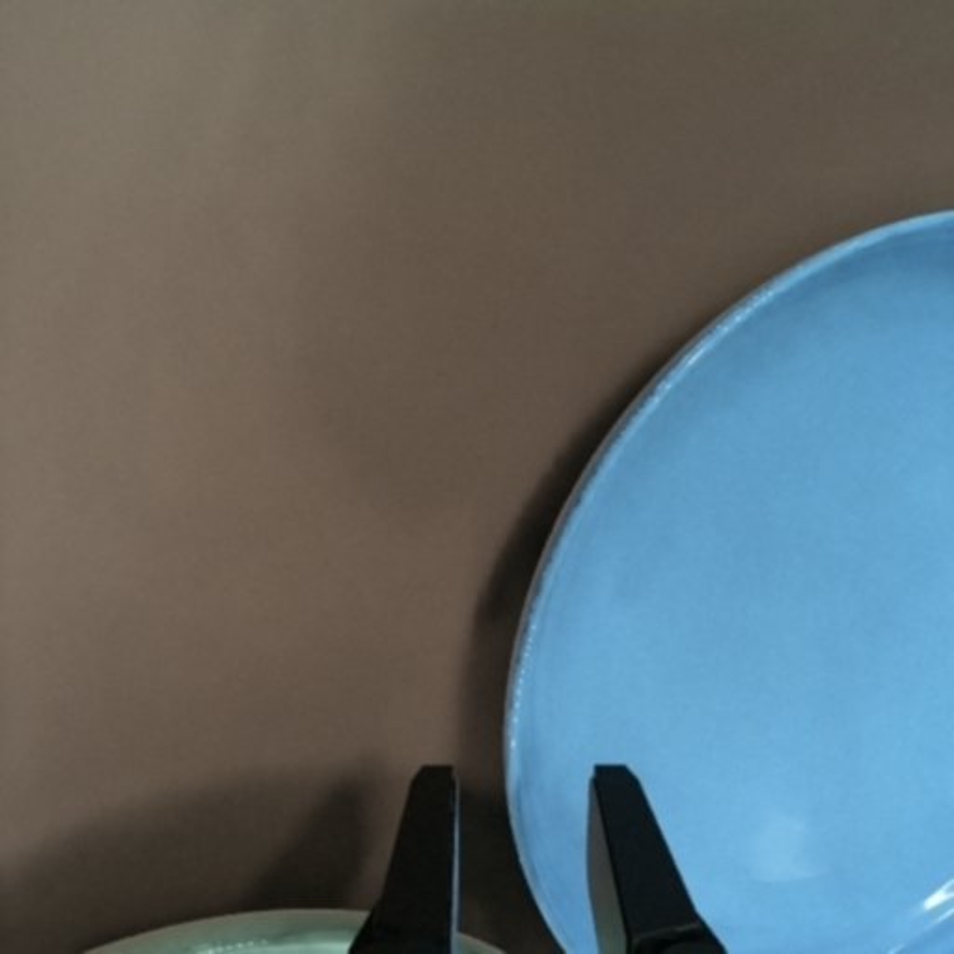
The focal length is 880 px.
You're trying to reach the spot at (941,146). Move left or right?
(A) right
(B) left
Answer: (A) right
How far must you still advance to be level with the spot at (941,146)?
(A) 0.078 meters
(B) 0.043 meters
Answer: (A) 0.078 meters
how far sideways is the spot at (60,662) from the tool tip
(A) 0.085 meters right
(B) 0.085 meters left
Answer: (B) 0.085 meters left
What's the sideways correction so the jaws line up with the spot at (854,190)?
(A) 0.073 meters left
(B) 0.073 meters right
Answer: (B) 0.073 meters right
In the direction the gripper is pointing, how far off is the spot at (854,190)?
(A) 0.035 meters
(B) 0.071 meters
Answer: (B) 0.071 meters
Would a 0.04 meters advance of the TCP along its approach vector fall short of the spot at (60,662)?
(A) Yes
(B) No
Answer: (B) No
